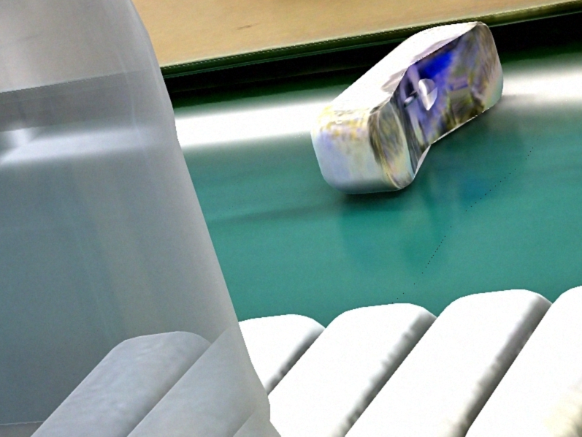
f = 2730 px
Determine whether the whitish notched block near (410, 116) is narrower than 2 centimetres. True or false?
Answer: false
